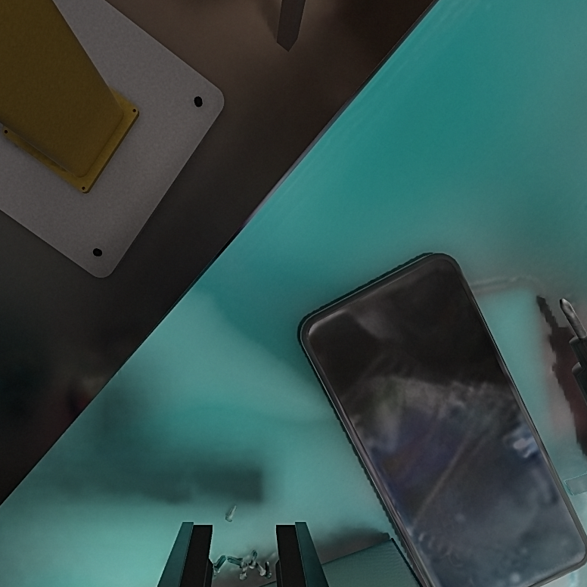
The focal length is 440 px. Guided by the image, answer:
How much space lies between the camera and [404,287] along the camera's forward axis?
21.1 cm

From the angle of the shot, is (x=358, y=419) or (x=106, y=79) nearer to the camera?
(x=358, y=419)

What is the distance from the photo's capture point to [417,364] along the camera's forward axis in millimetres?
210

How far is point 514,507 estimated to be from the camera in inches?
8.35

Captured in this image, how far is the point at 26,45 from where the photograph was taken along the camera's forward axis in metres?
0.552

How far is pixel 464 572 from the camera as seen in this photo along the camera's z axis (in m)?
0.209

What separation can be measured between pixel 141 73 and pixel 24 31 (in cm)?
38.1

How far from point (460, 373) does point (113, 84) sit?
3.015 ft

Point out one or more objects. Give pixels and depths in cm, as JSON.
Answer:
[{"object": "black phone", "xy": [441, 478], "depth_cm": 20.9}]

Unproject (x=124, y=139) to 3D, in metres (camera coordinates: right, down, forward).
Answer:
(-0.339, -0.298, 0.894)

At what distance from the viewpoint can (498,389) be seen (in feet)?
0.700

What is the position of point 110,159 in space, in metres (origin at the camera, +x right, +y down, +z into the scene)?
(-0.369, -0.260, 0.890)

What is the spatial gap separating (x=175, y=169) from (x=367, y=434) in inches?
31.97

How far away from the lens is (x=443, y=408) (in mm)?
211

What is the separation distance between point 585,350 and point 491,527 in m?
0.093

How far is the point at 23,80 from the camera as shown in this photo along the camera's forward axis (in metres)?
0.578

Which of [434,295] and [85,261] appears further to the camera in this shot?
[85,261]
